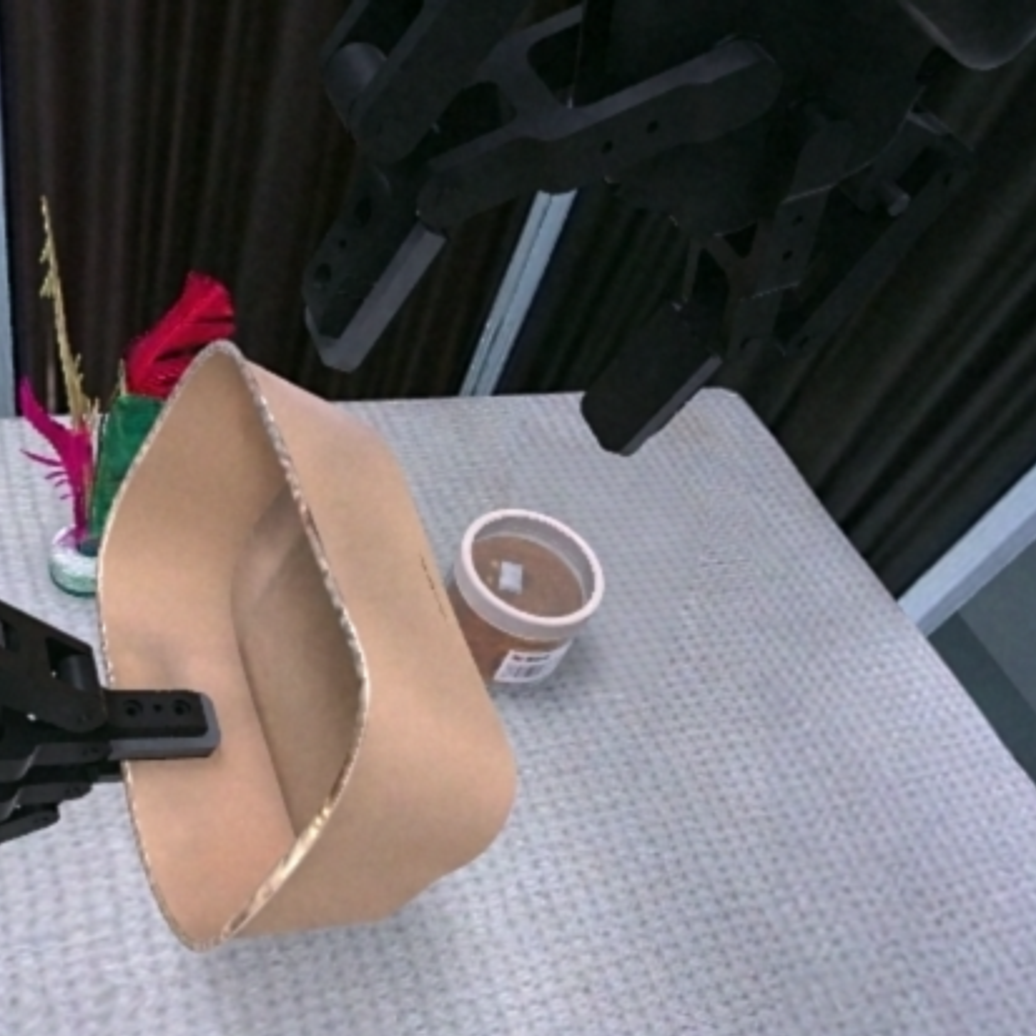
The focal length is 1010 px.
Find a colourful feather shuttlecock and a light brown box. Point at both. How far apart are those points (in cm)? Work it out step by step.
Colourful feather shuttlecock: at (91, 518), depth ≈ 51.6 cm
Light brown box: at (214, 573), depth ≈ 38.2 cm
Offset in the image plane ≈ 9.4 cm
Depth offset = 51.6 - 38.2 = 13.4 cm
Distance = √(offset in the image plane² + depth offset²) = √(9.4² + 13.4²) = 16.4 cm
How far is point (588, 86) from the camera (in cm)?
19.4
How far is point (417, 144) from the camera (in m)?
0.183
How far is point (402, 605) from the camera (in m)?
0.275
